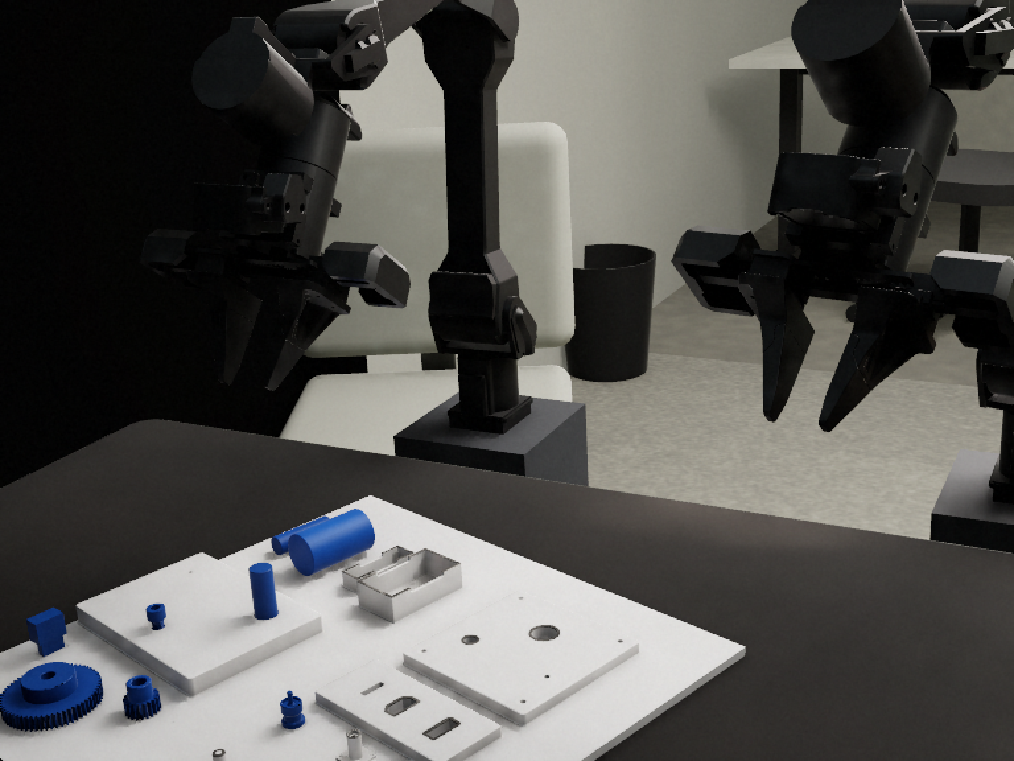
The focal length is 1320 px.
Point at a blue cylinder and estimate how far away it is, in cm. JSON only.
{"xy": [260, 604], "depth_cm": 89.3}
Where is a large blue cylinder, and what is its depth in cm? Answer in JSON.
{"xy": [342, 539], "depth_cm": 98.6}
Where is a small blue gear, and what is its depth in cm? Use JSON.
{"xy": [140, 688], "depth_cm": 81.1}
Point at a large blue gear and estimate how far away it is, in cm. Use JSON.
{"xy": [60, 682], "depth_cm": 82.3}
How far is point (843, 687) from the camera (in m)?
0.817
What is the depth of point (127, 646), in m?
0.886
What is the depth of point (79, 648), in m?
0.902
